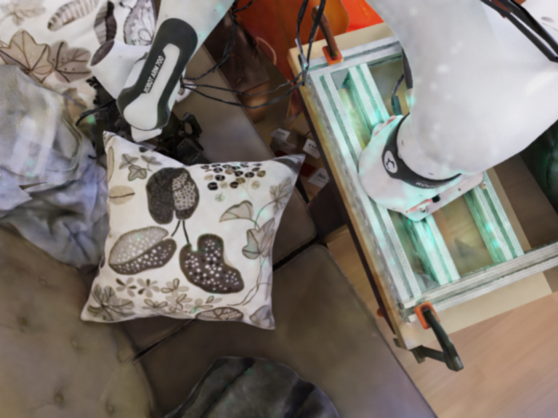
closer to viewer the point at <527, 265> vs the point at <61, 237>: The point at <527, 265>.
closer to viewer the point at <41, 213> vs the point at <350, 294>: The point at <41, 213>.
closer to viewer the point at <502, 351> vs the patterned pillow at <193, 271>: The patterned pillow at <193, 271>.
closer to viewer the crumpled grey cloth at <19, 145> vs the point at <522, 30>: The point at <522, 30>.
measured depth of the point at <22, 414>: 0.691 meters.
distance from the crumpled grey cloth at <19, 145> to the point at <22, 414>: 0.535 meters.
straight-line distance the patterned pillow at <193, 271> to the point at <527, 265>: 0.624 meters.
the point at <522, 30> to the point at <350, 294> straight line: 0.847 meters.
